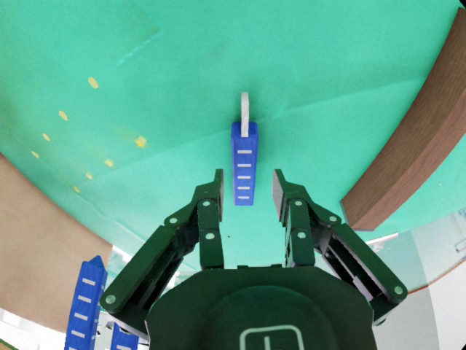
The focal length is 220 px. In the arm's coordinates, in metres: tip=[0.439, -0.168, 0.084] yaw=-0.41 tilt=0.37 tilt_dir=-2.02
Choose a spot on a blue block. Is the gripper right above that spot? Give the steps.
Blue block: at (241, 147)
Going straight down, the gripper lands at: (247, 163)
Offset right in the image ≈ -0.005 m
Offset up in the image ≈ 0.017 m
Image right, in the arm's axes = (cos(yaw), sin(yaw)) = (cos(-0.41), sin(-0.41)) = (0.917, -0.399)
Image up, in the arm's axes = (-sin(yaw), cos(yaw)) = (0.399, 0.917)
Move = offset right × image right + offset up × image up = -0.005 × (0.917, -0.399) + 0.017 × (0.399, 0.917) = (0.002, 0.018) m
Goal = tip + move = (0.439, -0.168) + (0.002, 0.018) = (0.441, -0.150) m
Distance to move = √(0.002² + 0.018²) = 0.018 m
Lined up (within 0.02 m)? 0.018 < 0.02, so yes
